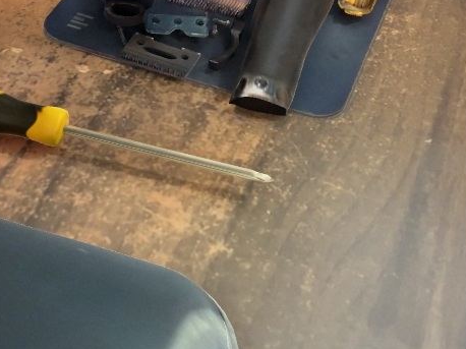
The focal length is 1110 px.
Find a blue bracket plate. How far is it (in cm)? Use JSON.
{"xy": [166, 27], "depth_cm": 64.5}
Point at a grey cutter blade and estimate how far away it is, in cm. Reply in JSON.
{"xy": [166, 63], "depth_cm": 62.4}
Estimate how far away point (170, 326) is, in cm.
43.5
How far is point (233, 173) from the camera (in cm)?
55.1
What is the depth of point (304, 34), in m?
0.643
